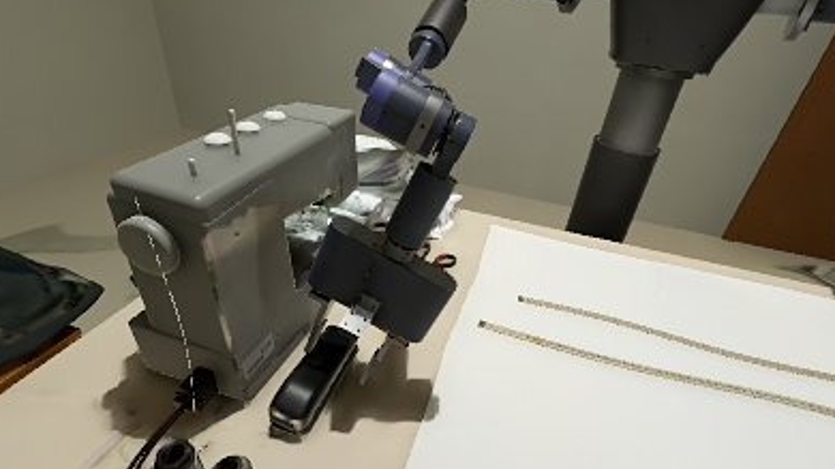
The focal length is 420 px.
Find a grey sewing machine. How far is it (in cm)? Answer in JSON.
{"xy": [253, 268], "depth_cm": 47.6}
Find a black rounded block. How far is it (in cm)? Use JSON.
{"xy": [298, 392], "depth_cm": 49.4}
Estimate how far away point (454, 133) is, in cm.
39.5
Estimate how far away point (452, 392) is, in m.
0.568
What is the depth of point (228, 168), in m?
0.436
